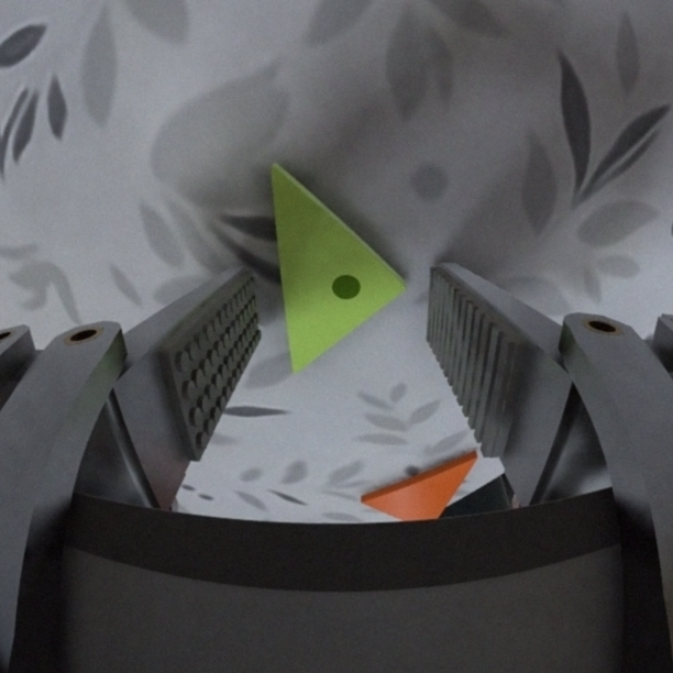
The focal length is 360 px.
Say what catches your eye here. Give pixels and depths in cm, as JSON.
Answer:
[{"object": "green small triangle", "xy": [327, 263], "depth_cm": 9.3}, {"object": "orange medium triangle", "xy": [417, 505], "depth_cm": 18.6}]

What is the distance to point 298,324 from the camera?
0.349 feet

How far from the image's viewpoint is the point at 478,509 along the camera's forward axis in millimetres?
382

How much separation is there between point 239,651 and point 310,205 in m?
0.085

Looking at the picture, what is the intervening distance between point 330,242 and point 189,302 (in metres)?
0.039

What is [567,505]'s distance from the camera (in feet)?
0.066

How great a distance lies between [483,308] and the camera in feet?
0.205

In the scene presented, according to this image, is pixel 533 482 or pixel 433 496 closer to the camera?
pixel 533 482

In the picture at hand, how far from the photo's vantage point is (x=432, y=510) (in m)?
0.192

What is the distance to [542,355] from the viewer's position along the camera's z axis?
0.043 metres

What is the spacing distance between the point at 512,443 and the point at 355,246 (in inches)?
2.37

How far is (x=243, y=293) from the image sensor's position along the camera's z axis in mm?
86

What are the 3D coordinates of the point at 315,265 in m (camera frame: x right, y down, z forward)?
(-0.006, -0.019, 0.094)

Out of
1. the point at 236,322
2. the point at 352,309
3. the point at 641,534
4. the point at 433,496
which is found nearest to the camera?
the point at 641,534

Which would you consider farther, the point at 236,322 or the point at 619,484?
the point at 236,322

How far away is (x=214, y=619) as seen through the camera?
14 mm

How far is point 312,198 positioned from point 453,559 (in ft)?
0.267

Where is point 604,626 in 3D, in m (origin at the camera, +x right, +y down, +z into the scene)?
(0.014, 0.016, 0.011)
